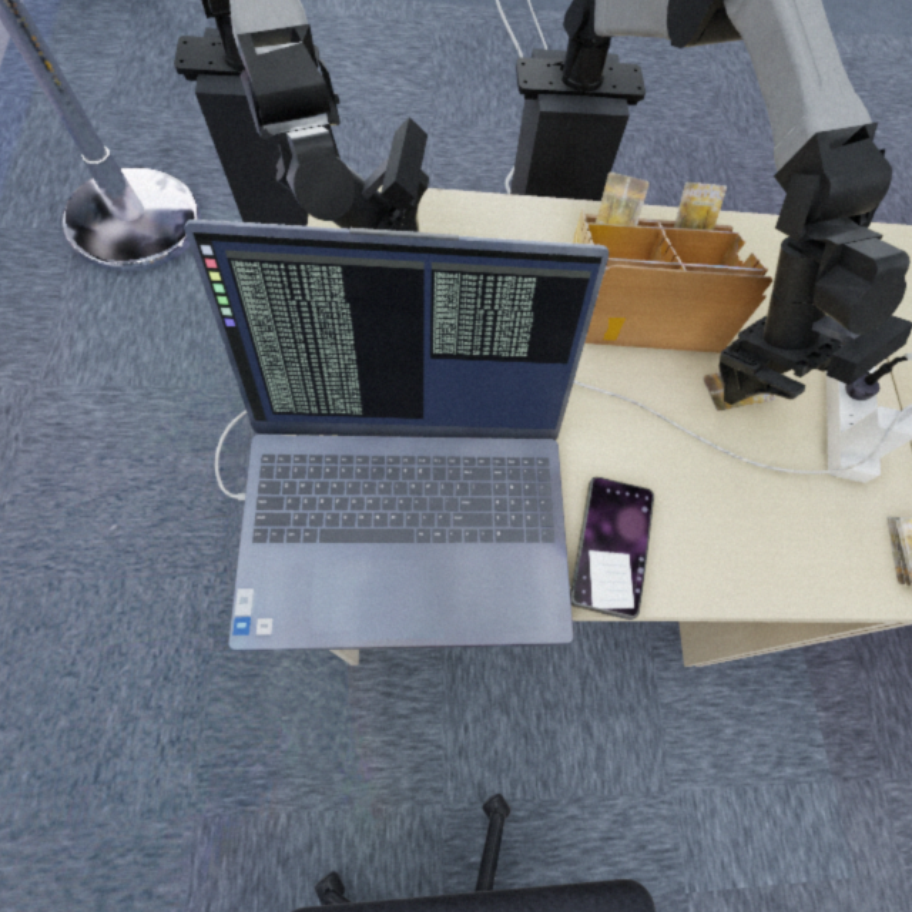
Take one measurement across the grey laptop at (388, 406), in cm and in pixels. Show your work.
Real size ≈ 39.3 cm
Opposite edges: (375, 648), (398, 231)
Size in pixels = sqrt((398 - 375)^2 + (648 - 231)^2) = 418 px
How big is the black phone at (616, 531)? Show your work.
Real size ≈ 15.8 cm
Opposite edges: (602, 613), (625, 483)
Size in pixels = sqrt((625 - 602)^2 + (613 - 483)^2) = 132 px
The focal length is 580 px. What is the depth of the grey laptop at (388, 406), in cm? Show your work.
Depth = focal length * real size / size in pixels = 580 * 39.3 / 418 = 54.5 cm
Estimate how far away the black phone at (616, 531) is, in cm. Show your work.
Depth = focal length * real size / size in pixels = 580 * 15.8 / 132 = 69.4 cm
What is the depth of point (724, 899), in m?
1.209
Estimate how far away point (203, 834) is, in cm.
116.3
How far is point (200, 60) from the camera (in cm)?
83.7
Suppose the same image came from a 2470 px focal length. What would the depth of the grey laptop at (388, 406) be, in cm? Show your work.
Depth = focal length * real size / size in pixels = 2470 * 39.3 / 418 = 232.2 cm
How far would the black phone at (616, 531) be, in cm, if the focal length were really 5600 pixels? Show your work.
Depth = focal length * real size / size in pixels = 5600 * 15.8 / 132 = 670.3 cm
